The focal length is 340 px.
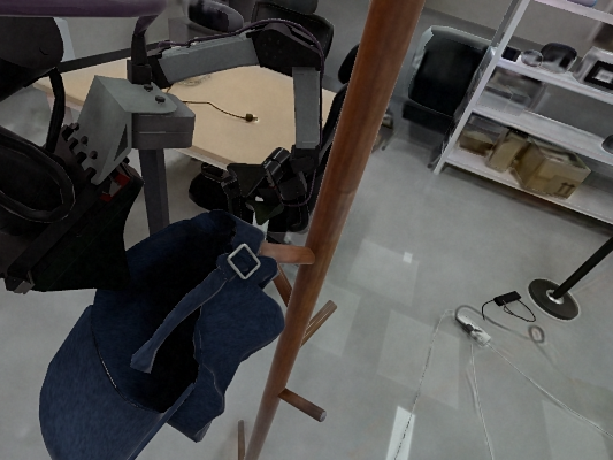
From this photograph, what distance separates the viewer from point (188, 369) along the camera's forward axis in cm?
35.0

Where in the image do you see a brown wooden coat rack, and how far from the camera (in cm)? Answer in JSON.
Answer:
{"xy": [328, 214], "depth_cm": 30.5}

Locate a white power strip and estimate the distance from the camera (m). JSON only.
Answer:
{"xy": [459, 320], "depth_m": 1.772}

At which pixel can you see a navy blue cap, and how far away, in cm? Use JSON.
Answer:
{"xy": [166, 357], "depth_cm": 32.9}

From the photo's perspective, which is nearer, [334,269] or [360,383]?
[360,383]

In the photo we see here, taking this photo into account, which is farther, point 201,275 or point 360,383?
point 360,383

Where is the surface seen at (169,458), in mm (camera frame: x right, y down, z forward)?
(-444, 747, 1140)

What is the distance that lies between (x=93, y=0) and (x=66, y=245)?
0.171 meters

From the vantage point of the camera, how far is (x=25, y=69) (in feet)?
0.452

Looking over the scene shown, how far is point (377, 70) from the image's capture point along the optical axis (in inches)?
8.81

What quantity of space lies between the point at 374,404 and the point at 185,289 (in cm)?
130.7

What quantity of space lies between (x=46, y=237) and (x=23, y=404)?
137.4cm

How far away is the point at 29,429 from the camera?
1.135 m

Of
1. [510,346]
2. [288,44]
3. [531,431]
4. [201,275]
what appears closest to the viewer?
[201,275]

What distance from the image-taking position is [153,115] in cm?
21.1

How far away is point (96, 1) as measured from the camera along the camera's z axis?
0.358ft

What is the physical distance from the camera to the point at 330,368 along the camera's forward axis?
4.822 ft

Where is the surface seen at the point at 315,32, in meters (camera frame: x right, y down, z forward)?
(0.056, -1.105, 1.908)

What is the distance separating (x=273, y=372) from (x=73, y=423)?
273 mm

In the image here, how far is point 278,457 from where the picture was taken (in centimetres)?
119.3
